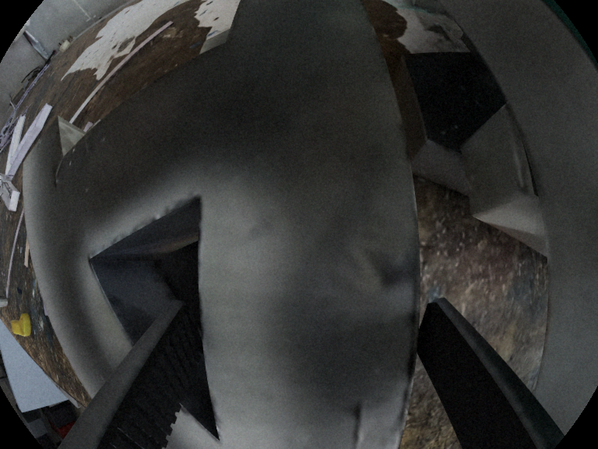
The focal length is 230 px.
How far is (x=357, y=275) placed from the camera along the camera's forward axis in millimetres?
67

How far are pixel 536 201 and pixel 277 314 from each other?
11.6 cm

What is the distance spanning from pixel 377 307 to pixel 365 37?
11.2 centimetres

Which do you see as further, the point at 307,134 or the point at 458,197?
the point at 458,197

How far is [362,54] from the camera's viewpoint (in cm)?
7.9

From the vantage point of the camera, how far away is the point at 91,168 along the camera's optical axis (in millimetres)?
84

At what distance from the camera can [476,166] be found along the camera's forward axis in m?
0.104

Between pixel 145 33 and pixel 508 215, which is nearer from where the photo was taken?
pixel 508 215

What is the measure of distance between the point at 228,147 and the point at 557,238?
0.133m

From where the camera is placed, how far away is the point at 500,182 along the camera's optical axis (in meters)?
0.084

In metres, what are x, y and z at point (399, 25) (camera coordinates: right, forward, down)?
(0.126, 0.199, -0.250)

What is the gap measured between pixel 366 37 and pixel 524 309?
0.866 feet

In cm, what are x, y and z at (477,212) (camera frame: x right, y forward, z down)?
(10.1, 10.6, -0.7)

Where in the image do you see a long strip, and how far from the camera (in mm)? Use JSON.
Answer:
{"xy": [87, 100], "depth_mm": 230}

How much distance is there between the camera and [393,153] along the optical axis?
0.071 meters

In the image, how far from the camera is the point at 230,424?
0.063 meters

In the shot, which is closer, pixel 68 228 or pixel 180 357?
pixel 180 357

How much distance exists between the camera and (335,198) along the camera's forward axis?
7.1cm
